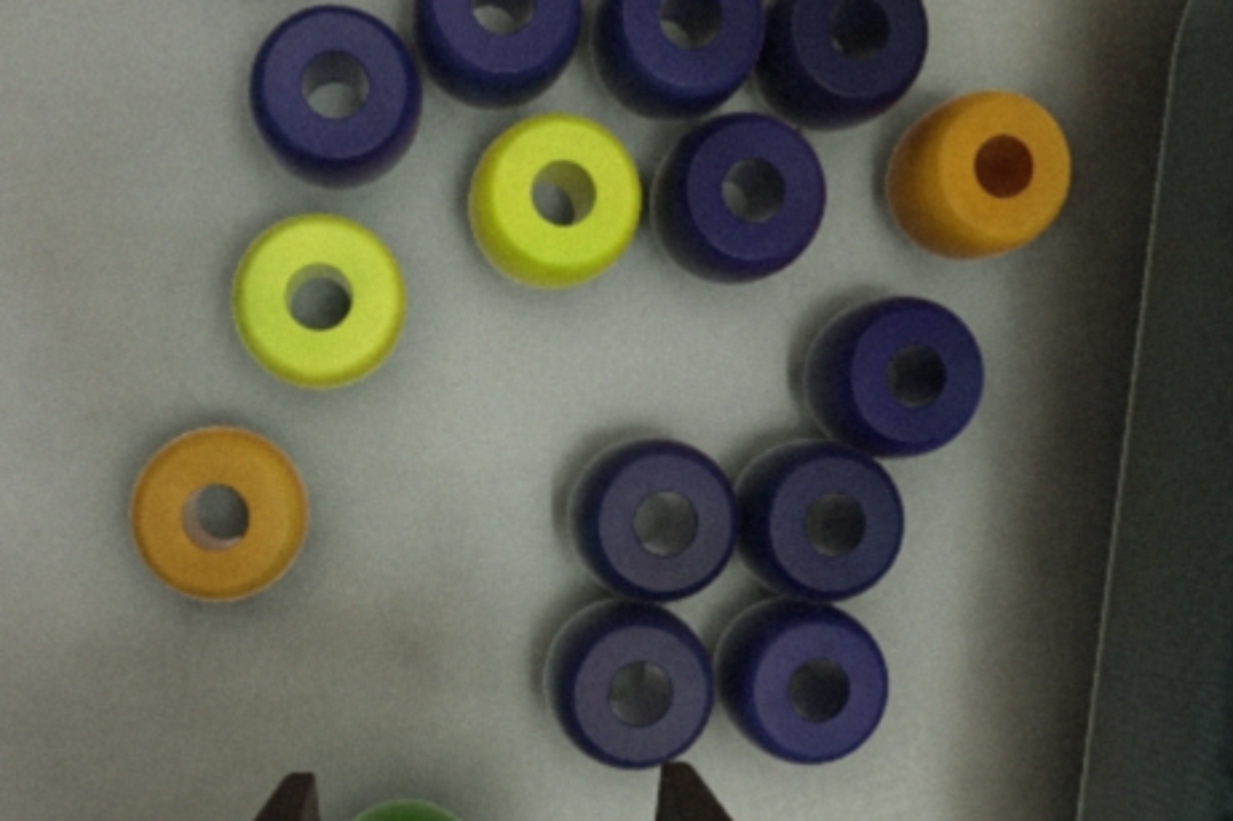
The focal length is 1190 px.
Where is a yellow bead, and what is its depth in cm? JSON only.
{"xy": [327, 258], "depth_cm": 19.0}
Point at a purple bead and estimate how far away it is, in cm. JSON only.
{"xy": [849, 710], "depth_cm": 20.2}
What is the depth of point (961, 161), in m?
0.201
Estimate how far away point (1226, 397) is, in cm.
18.3
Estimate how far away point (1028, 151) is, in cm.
20.3
